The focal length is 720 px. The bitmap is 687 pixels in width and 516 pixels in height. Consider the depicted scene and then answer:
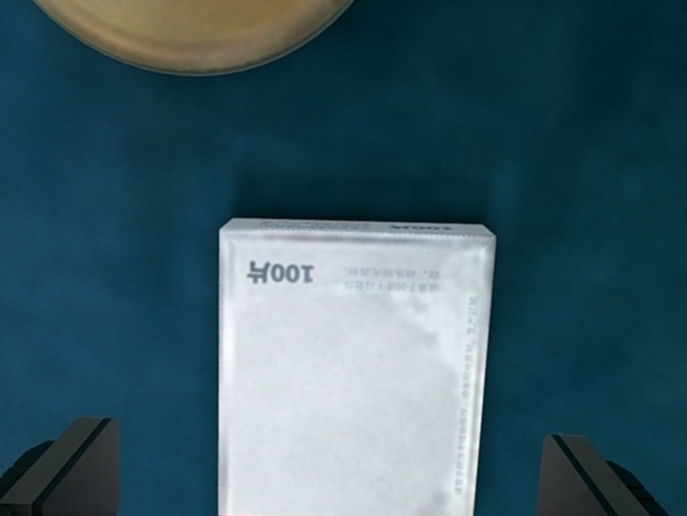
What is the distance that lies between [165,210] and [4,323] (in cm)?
5.5

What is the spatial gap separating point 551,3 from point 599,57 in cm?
1.8

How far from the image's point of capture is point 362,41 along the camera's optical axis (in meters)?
0.179

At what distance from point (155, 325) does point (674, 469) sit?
15.0 centimetres

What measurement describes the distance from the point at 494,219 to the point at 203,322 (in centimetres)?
8.2

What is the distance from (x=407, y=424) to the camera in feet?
0.587

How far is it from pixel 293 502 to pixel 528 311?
8.0 cm

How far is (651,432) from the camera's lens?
0.650ft

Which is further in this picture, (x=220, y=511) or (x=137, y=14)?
(x=220, y=511)

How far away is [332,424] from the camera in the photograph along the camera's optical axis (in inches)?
7.06

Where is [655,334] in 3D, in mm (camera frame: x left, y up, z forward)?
(-84, -21, 192)

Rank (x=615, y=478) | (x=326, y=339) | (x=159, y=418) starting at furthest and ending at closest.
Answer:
(x=159, y=418), (x=326, y=339), (x=615, y=478)

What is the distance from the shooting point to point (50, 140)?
185mm

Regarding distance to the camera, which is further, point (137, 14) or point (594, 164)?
point (594, 164)

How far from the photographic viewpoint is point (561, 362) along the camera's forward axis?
0.638ft

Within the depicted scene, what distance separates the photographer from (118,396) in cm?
19.9

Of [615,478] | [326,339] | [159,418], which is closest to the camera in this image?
[615,478]

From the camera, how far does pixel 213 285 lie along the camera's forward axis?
0.630 ft

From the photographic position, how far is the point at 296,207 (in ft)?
0.616

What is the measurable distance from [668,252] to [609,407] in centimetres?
4.5

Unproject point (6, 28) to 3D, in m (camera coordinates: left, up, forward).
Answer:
(0.084, 0.057, 0.180)

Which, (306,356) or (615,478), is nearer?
(615,478)

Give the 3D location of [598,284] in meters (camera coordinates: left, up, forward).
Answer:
(-0.068, -0.007, 0.190)
